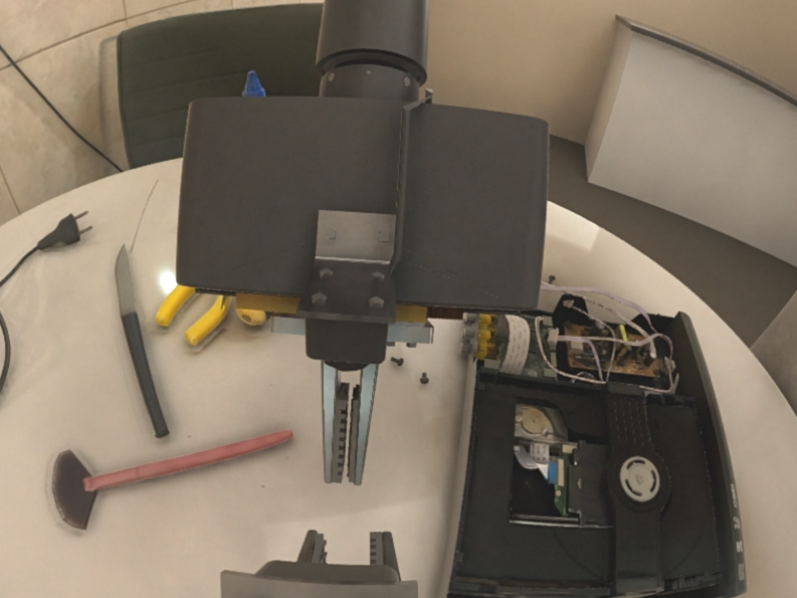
For a straight-on approach to the black power cord at (54, 238), what lateral and vertical repositioning does the gripper need first? Answer: 329 mm left; 137 mm up
Tool tip moves 100 mm along its heading. Still short of the black power cord at (54, 238) afterwards? Answer: Yes
How far does the hand need to go straight ahead to be even with the yellow handled pliers at (210, 325)? Answer: 170 mm
How far must the end effector move forward until its tips are level with the black handled knife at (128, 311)? Answer: 180 mm
Compute the lateral displacement of the black handled knife from the center of the fingertips. Answer: 192 mm left
what is distance of the spot at pixel (741, 547) to the camera Answer: 139 mm
What depth would a depth sensor at the camera report for the spot at pixel (207, 157)? Answer: 145 mm
